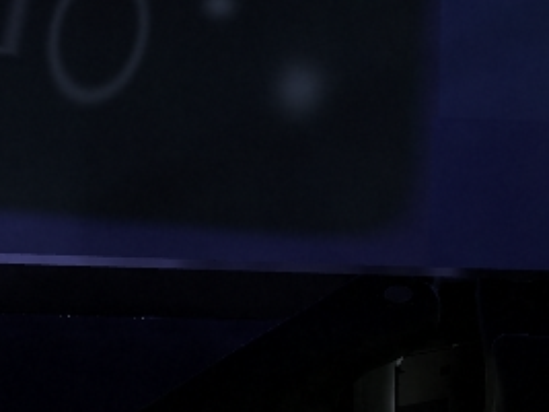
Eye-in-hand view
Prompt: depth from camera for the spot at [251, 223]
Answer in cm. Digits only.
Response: 10.6

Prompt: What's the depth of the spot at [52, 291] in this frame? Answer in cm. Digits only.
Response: 23.9

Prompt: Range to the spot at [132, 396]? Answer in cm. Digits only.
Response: 18.6

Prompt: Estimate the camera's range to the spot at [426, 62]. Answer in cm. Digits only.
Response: 10.8

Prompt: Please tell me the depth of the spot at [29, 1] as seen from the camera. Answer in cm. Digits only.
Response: 11.6

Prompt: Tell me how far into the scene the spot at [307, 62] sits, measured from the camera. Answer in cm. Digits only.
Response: 11.0

